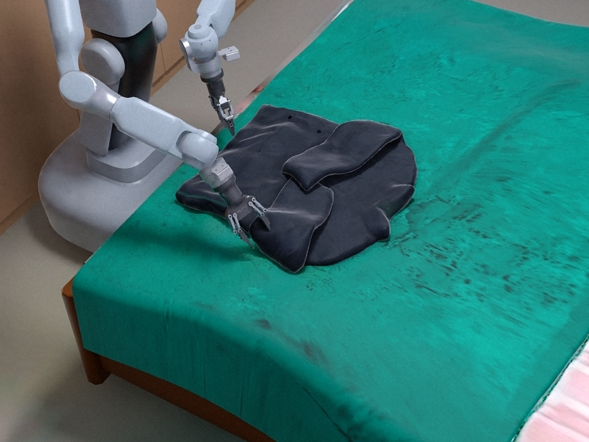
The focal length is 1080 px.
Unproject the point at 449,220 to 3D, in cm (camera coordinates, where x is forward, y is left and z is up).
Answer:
(297.0, -42.6, 0.1)

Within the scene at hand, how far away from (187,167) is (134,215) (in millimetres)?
248

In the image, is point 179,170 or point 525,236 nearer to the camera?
point 525,236

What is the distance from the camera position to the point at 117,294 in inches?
112.67

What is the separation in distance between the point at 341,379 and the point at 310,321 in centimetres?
18.8

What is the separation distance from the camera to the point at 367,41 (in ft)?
11.76

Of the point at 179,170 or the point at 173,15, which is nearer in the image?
the point at 179,170

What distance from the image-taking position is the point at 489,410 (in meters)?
2.53

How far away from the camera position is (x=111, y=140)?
11.573 feet

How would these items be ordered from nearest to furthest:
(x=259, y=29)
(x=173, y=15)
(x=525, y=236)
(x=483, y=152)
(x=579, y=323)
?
(x=579, y=323)
(x=525, y=236)
(x=483, y=152)
(x=173, y=15)
(x=259, y=29)

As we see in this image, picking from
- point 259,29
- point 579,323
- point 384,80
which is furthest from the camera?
point 259,29

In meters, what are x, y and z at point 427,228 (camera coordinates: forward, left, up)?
(2.951, -0.364, -0.021)

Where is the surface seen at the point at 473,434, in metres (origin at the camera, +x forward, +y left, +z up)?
(2.492, -0.412, -0.491)

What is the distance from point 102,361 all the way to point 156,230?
48.7 centimetres

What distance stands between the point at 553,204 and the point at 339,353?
0.80 meters

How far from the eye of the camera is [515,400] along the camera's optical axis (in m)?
2.54

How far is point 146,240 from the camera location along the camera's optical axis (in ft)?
9.82

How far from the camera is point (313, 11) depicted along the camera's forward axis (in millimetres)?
4677

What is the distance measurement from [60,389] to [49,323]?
27.8cm

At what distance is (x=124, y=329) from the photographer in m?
2.92

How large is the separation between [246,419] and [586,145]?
1271 millimetres

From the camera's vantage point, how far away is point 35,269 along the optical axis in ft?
12.05

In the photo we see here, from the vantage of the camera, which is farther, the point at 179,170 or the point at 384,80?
the point at 384,80
